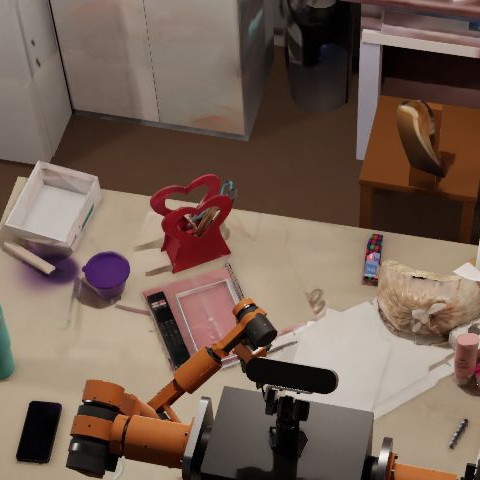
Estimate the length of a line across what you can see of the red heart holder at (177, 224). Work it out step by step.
Actual size ≈ 16.8 cm
Opposite edges: (165, 231), (229, 212)
Size in pixels = sqrt((229 - 165)^2 + (231 - 212)^2) = 67 px
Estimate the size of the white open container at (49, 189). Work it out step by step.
Actual size ≈ 21.5 cm
Opposite edges: (37, 242), (75, 170)
Size in pixels = sqrt((75 - 37)^2 + (242 - 170)^2) = 81 px
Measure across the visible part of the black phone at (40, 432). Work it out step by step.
Actual size ≈ 8.1 cm
Opposite edges: (23, 428), (55, 436)
Size in pixels = sqrt((55 - 23)^2 + (436 - 428)^2) = 33 px
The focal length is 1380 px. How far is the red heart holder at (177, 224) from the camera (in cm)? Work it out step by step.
Depth = focal length * actual size / size in pixels = 1380 * 16.8 / 67 = 346.0 cm
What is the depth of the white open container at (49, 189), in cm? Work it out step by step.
Depth = focal length * actual size / size in pixels = 1380 * 21.5 / 81 = 366.3 cm
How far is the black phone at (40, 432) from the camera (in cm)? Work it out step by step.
Depth = focal length * actual size / size in pixels = 1380 * 8.1 / 33 = 338.7 cm
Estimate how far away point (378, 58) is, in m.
4.30
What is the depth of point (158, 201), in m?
3.37
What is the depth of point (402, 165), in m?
4.11
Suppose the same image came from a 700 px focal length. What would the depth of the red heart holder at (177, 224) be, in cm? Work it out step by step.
Depth = focal length * actual size / size in pixels = 700 * 16.8 / 67 = 175.5 cm
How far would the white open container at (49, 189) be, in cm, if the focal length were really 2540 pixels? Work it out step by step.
Depth = focal length * actual size / size in pixels = 2540 * 21.5 / 81 = 674.2 cm
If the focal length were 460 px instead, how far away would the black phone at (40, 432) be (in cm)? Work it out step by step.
Depth = focal length * actual size / size in pixels = 460 * 8.1 / 33 = 112.9 cm
